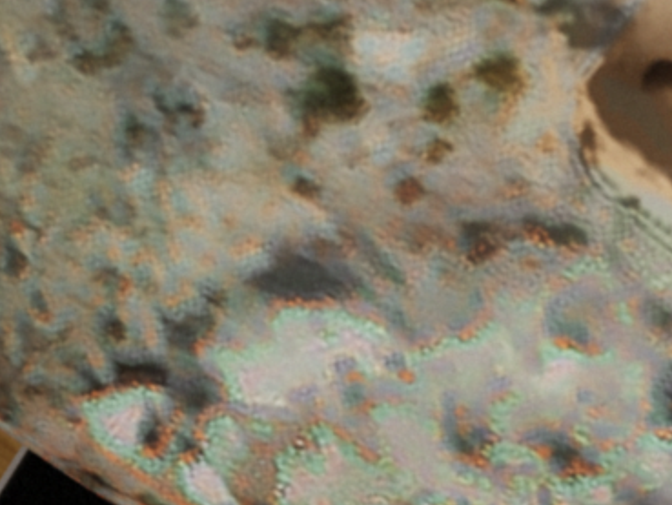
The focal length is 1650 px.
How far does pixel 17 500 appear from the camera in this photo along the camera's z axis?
0.756 metres

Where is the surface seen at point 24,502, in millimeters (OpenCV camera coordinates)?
(-140, 112, 759)

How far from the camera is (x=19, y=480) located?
0.769 metres

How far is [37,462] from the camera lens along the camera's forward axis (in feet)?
2.585

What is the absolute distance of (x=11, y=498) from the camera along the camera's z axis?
75.5 centimetres

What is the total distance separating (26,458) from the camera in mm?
787

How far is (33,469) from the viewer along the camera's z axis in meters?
0.782

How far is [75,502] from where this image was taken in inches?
30.80

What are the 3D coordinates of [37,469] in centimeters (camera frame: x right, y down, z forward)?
(-13.8, 10.1, 78.4)

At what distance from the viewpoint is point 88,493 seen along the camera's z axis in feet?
2.606

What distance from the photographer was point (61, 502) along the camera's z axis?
775 millimetres
